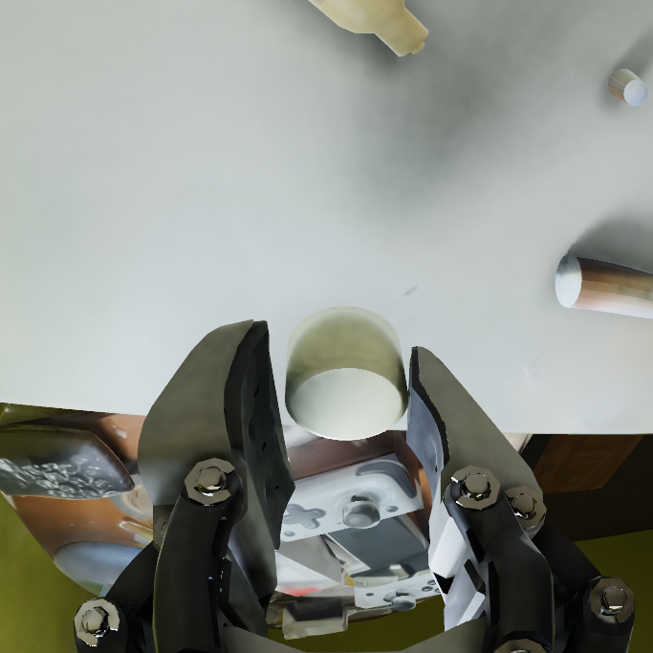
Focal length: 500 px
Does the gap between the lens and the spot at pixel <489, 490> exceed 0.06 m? yes
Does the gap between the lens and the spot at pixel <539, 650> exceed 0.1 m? no
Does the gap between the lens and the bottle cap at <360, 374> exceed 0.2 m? no
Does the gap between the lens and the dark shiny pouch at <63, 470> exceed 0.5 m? no
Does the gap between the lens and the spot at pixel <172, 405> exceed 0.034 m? yes
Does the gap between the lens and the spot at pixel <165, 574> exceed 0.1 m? no
